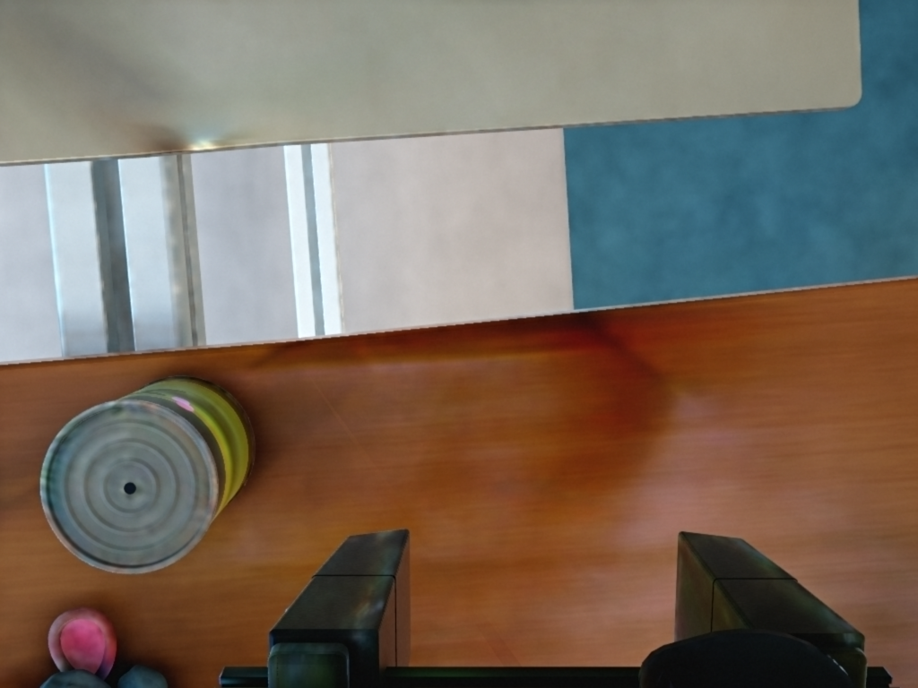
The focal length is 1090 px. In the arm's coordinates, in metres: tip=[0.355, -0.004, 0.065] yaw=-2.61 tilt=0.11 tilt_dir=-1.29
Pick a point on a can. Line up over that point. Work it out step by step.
Can: at (139, 498)
Going straight down, the gripper lands at: (498, 462)
Gap right in the picture: about -0.091 m
Gap up in the picture: about 0.003 m
Picture right, in the arm's axes = (cos(yaw), sin(yaw)) = (cos(-2.61), sin(-2.61)) = (-0.862, -0.507)
Picture up, in the arm's axes = (-sin(yaw), cos(yaw)) = (0.507, -0.862)
Move = gap right * picture right + gap up * picture up = -0.091 * (-0.862, -0.507) + 0.003 * (0.507, -0.862) = (0.080, 0.044) m
New position = tip + move = (0.355, -0.004) + (0.080, 0.044) = (0.435, 0.040) m
Distance to move = sqrt(0.080^2 + 0.044^2) = 0.091 m
Lined up to begin with (within 0.02 m)? 0.091 >= 0.02, so no
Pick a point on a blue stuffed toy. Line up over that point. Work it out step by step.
Blue stuffed toy: at (77, 644)
Going straight down, the gripper lands at: (498, 462)
Gap right in the picture: about -0.123 m
Gap up in the picture: about -0.051 m
Picture right, in the arm's axes = (cos(yaw), sin(yaw)) = (cos(-2.61), sin(-2.61)) = (-0.862, -0.507)
Picture up, in the arm's axes = (-sin(yaw), cos(yaw)) = (0.507, -0.862)
Move = gap right * picture right + gap up * picture up = -0.123 * (-0.862, -0.507) + (-0.051) * (0.507, -0.862) = (0.080, 0.106) m
New position = tip + move = (0.355, -0.004) + (0.080, 0.106) = (0.435, 0.102) m
Distance to move = sqrt(0.080^2 + 0.106^2) = 0.133 m
Lined up to begin with (within 0.02 m)? 0.133 >= 0.02, so no
